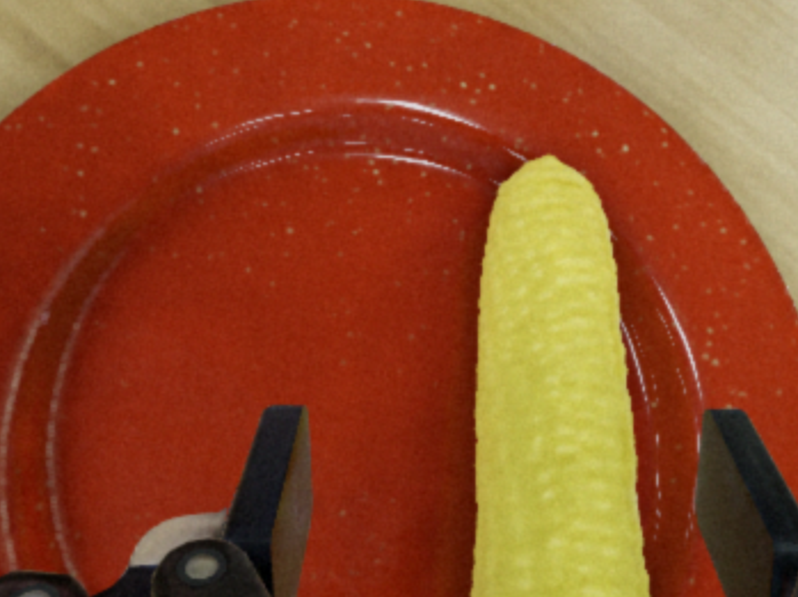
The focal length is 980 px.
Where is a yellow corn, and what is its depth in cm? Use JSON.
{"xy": [554, 273], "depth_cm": 26.1}
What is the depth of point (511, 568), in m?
0.229
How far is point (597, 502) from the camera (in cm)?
23.3
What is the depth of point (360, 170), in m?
0.304
